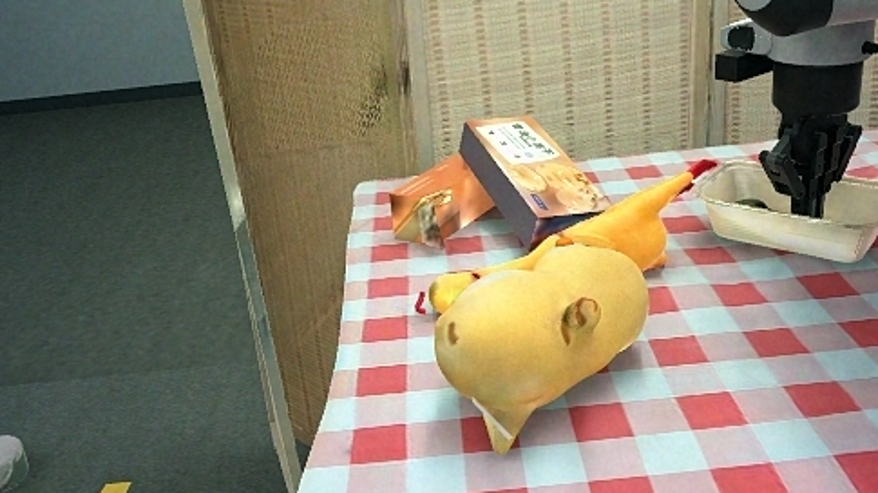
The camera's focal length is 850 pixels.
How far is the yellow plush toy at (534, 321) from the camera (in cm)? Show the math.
Real span ~ 10.1 cm
Edge pixels: (492, 273), (583, 378)
Apparent span = sqrt((583 - 492)**2 + (378 - 273)**2) = 139 px
Depth = focal length * real span / apparent span = 850 * 10.1 / 139 = 61.8 cm
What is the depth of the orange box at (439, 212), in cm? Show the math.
Real span ~ 7.8 cm
Edge pixels: (414, 177), (454, 233)
Apparent span = sqrt((454 - 414)**2 + (233 - 177)**2) = 69 px
Depth = focal length * real span / apparent span = 850 * 7.8 / 69 = 96.1 cm
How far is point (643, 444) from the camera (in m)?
0.590
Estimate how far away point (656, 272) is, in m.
0.813
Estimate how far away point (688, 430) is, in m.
0.599
